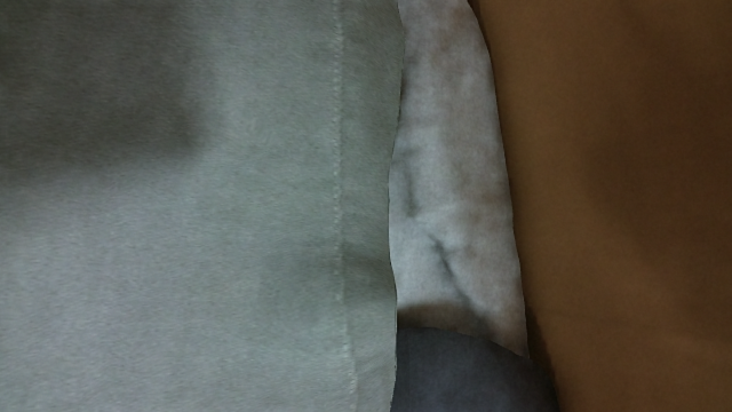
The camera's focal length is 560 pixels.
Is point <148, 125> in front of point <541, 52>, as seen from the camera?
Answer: Yes.
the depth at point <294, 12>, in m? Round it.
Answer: ~0.18 metres.
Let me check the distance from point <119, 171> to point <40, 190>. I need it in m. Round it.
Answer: ~0.02 metres.
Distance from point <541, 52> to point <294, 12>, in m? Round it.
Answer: ~0.11 metres.
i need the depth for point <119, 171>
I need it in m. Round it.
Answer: ~0.15 metres.
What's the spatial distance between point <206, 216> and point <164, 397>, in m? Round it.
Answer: ~0.05 metres.
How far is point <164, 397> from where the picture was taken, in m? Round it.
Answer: ~0.15 metres.
